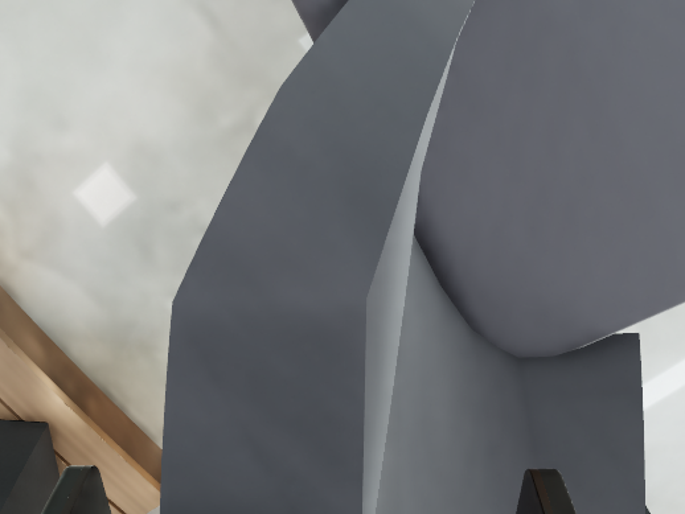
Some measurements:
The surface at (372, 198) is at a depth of 12 cm.
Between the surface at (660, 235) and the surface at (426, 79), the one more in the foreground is the surface at (426, 79).
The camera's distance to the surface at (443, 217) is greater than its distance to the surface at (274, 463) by 33 cm.
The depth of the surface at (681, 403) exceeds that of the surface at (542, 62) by 67 cm.
